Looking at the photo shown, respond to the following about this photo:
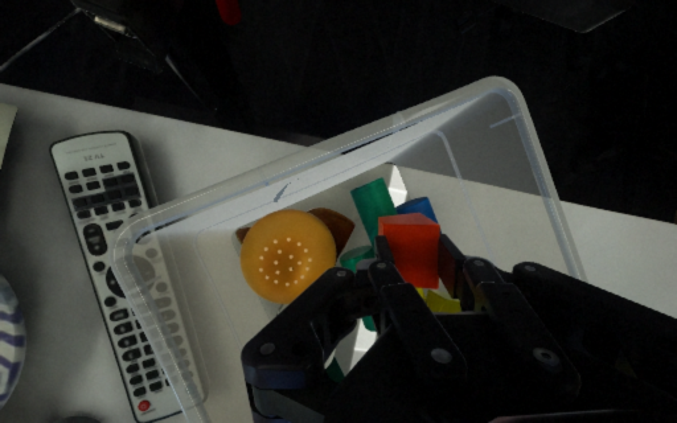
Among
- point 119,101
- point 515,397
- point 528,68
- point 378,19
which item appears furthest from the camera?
point 528,68

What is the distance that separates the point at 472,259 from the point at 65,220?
26.9 cm

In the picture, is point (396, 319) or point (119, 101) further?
point (119, 101)

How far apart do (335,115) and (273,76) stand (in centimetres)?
24.9

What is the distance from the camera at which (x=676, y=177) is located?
1.306 meters

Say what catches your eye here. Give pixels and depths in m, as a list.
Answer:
- toy burger bun [294, 250]: 0.196 m

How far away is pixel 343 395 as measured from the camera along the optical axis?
0.067m

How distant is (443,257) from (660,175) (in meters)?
1.857

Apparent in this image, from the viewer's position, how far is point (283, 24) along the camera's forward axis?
0.944 m

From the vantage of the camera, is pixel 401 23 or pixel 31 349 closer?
pixel 31 349

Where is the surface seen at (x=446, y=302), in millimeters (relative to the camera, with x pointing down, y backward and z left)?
(74, -224, -88)

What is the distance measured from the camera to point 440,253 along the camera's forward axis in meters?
0.153

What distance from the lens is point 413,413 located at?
0.062 metres

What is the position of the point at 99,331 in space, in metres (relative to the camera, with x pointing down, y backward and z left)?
(0.089, -0.205, 0.178)

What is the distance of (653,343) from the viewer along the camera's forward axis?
2.91 inches

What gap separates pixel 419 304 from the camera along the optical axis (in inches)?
3.50

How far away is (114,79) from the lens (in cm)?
85.3

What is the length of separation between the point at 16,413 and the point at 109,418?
59 mm
